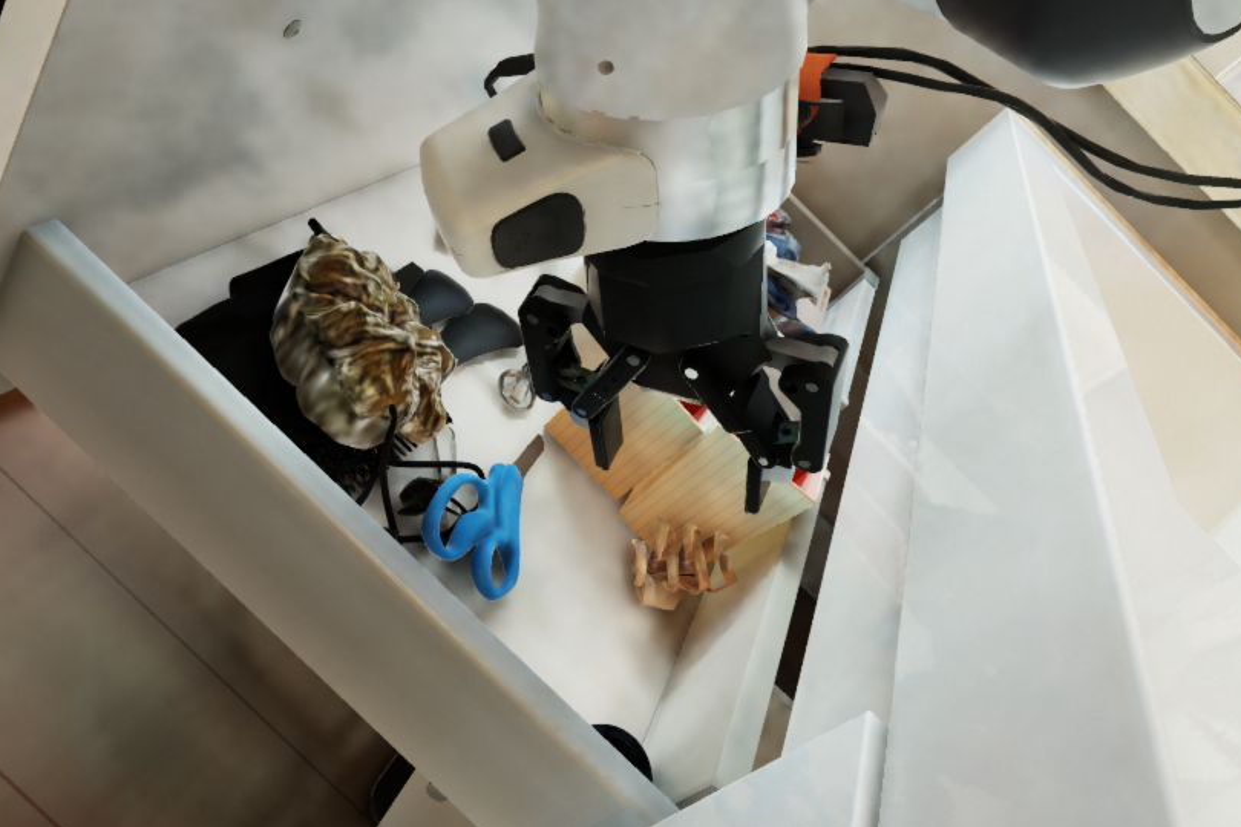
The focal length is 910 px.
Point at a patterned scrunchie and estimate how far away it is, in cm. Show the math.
Pixel: (348, 380)
Edges: (294, 268), (422, 444)
Span in pixels = sqrt((422 - 294)**2 + (444 - 268)**2) = 218 px
True span ~ 10.2 cm
Depth = focal length * true span / span in pixels = 910 * 10.2 / 218 = 42.6 cm
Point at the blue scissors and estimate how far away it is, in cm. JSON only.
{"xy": [498, 483], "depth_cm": 46.5}
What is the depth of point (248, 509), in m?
0.333
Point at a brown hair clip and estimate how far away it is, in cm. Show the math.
Pixel: (658, 588)
Edges: (631, 570), (721, 552)
Span in pixels = sqrt((721 - 631)**2 + (570 - 552)**2) = 92 px
True span ~ 5.2 cm
Depth = focal length * true span / span in pixels = 910 * 5.2 / 92 = 51.4 cm
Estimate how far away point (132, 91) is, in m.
0.304
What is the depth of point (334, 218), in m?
0.537
